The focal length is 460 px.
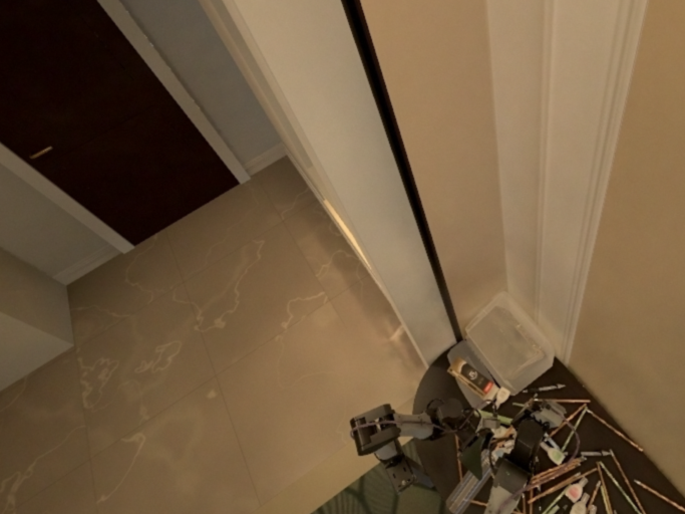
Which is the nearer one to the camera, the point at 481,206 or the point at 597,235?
the point at 597,235

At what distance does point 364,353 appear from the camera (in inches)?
104.26

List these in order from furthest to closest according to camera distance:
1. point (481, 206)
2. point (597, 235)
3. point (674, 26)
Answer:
1. point (481, 206)
2. point (597, 235)
3. point (674, 26)

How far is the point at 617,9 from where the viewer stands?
518mm

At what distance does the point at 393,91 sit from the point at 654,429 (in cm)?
115.1

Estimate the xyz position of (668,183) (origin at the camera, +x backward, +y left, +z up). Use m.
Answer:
(-0.618, -0.488, 0.110)

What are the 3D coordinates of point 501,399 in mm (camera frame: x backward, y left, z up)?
(-1539, -555, -486)

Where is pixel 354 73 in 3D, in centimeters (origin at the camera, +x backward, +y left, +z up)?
(-73.6, -2.3, 30.0)

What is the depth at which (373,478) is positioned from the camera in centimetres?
229.5

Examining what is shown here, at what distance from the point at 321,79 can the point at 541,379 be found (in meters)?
1.306

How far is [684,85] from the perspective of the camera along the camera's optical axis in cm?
50.2

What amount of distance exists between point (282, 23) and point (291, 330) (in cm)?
239.5

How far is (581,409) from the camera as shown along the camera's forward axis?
1.443m

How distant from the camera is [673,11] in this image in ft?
1.516

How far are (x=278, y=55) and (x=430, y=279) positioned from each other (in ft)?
2.652

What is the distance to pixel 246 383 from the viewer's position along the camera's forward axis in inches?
110.65

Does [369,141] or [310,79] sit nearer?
[310,79]

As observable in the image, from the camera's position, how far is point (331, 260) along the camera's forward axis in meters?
3.073

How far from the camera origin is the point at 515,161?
99.0cm

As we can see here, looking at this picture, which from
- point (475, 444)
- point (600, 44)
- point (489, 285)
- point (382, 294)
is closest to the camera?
point (600, 44)

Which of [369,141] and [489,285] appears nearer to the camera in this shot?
[369,141]

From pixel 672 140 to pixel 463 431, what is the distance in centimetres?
105.7

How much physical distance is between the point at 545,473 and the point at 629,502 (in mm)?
243
